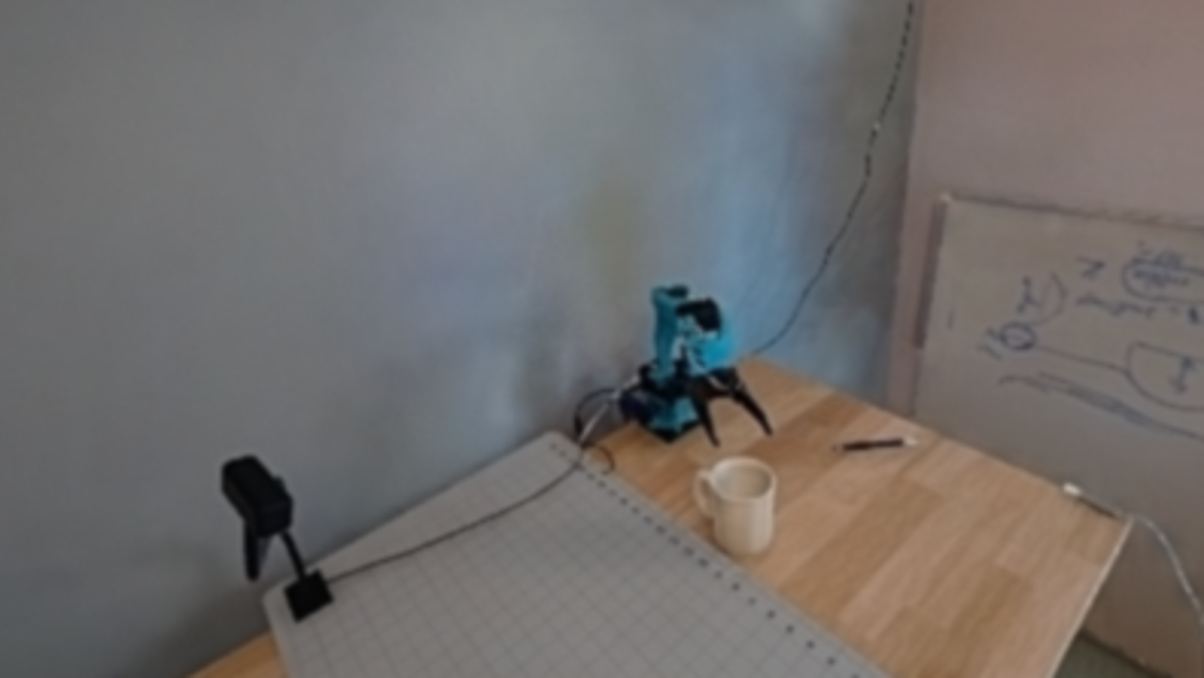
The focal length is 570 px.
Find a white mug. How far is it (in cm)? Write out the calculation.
Position in the image: (740, 518)
Opposite edges: (723, 462), (760, 550)
Apparent span = sqrt((760 - 723)**2 + (550 - 462)**2) = 95 px
Actual span ~ 11.5 cm
Distance = focal length * actual span / apparent span = 570 * 11.5 / 95 = 69.0 cm
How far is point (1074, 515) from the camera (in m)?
0.739
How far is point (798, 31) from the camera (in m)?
1.121
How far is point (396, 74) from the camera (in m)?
0.716
